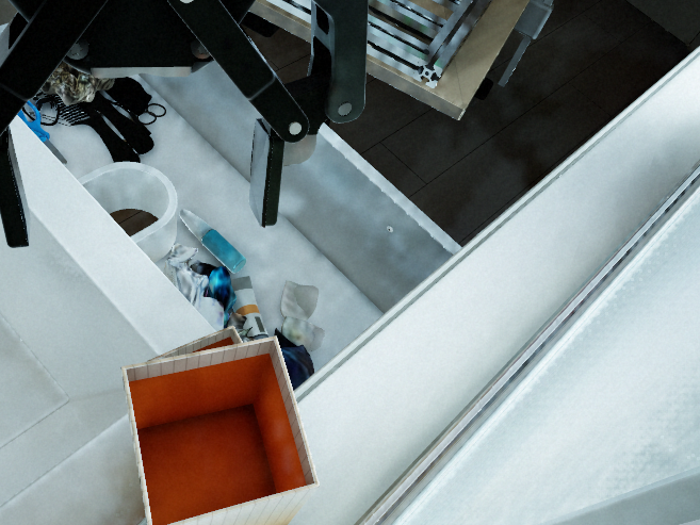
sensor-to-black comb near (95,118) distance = 930 mm
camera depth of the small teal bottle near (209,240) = 845 mm
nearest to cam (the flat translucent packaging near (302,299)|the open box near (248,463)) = the open box
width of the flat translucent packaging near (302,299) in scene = 50 mm
